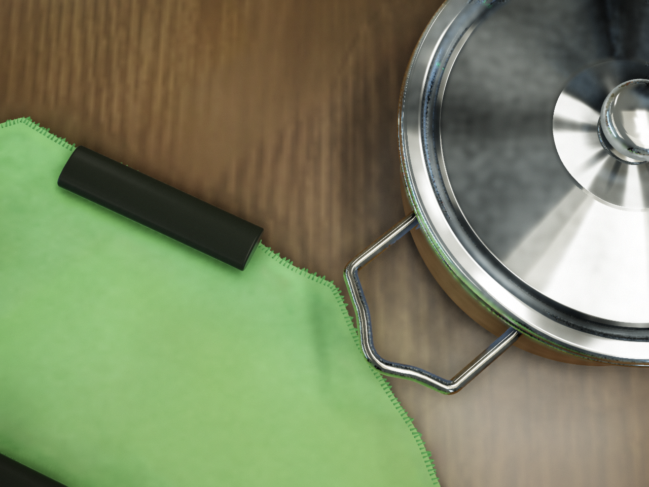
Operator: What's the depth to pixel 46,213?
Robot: approx. 238 millimetres
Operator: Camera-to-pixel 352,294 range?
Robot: approx. 215 millimetres
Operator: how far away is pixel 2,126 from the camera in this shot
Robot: approx. 243 millimetres
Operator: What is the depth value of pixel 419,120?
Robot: approx. 217 millimetres
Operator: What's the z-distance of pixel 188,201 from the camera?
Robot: approx. 235 millimetres
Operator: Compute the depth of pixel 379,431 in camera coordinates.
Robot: approx. 230 millimetres
